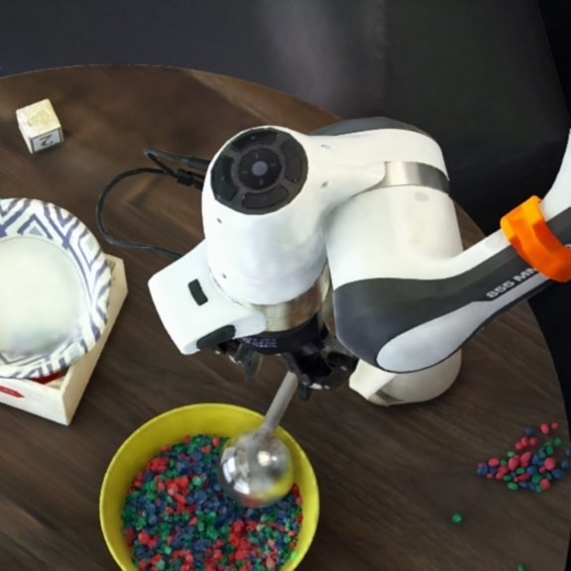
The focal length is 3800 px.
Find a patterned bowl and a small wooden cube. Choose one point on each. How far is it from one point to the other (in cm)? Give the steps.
Patterned bowl: at (39, 290), depth ≈ 315.3 cm
Small wooden cube: at (42, 127), depth ≈ 324.3 cm
Gap in the image plane ≈ 13.9 cm
Depth gap = 324.3 - 315.3 = 9.0 cm
Total distance = √(gap in the image plane² + depth gap²) = √(13.9² + 9.0²) = 16.6 cm
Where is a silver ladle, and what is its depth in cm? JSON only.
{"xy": [258, 469], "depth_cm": 303.8}
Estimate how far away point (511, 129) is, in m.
4.00
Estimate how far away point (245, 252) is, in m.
2.70
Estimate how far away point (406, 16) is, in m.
4.06
